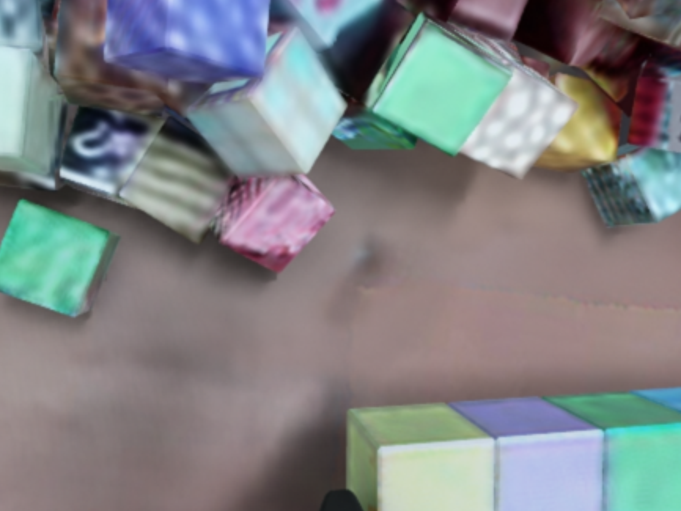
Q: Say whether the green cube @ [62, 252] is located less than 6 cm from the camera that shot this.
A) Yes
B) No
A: B) No
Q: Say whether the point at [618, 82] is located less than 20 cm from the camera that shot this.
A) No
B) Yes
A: B) Yes
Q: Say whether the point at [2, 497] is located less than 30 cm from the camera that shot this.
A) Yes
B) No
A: A) Yes
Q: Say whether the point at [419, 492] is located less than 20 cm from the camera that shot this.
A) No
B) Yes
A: B) Yes
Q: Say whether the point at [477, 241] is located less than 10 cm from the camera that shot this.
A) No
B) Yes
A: A) No
